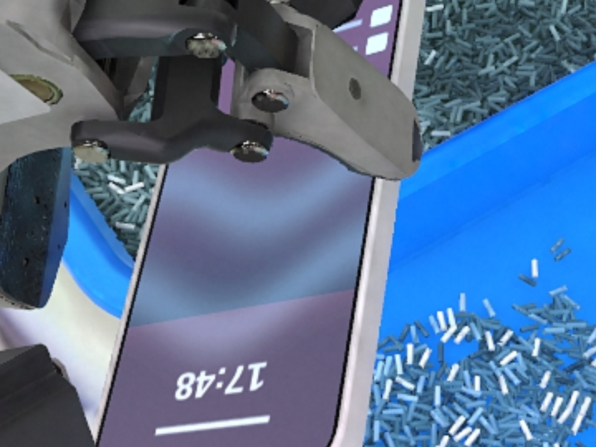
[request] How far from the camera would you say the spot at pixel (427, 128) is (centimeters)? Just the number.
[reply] 62.6
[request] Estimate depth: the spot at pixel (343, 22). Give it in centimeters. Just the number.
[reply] 37.4
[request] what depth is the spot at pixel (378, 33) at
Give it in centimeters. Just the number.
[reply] 37.0
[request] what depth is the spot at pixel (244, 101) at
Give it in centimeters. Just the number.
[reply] 28.1
